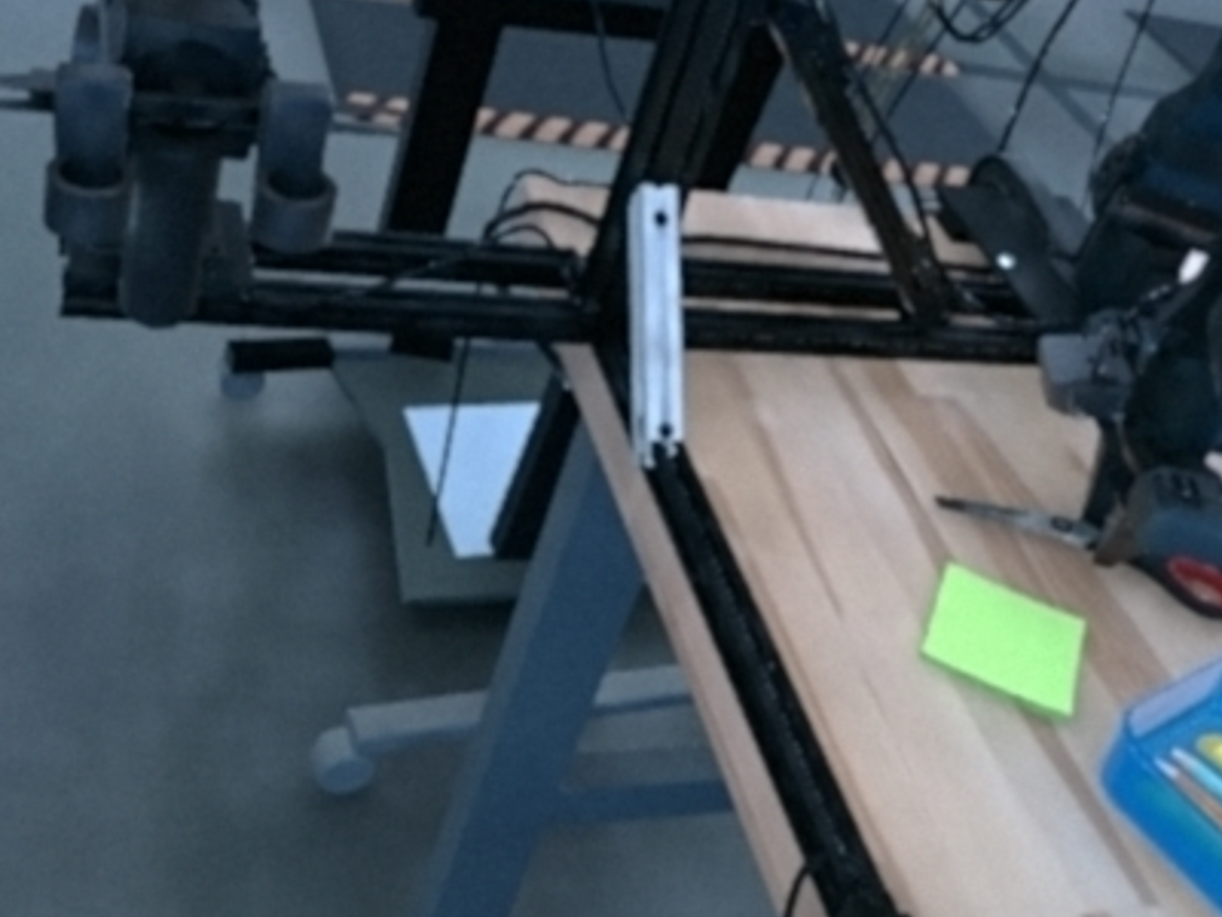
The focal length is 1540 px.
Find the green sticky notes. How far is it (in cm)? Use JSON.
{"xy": [1006, 649], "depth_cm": 76.3}
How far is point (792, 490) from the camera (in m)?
0.824
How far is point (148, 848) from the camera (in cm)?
146.4
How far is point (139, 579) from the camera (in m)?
1.722
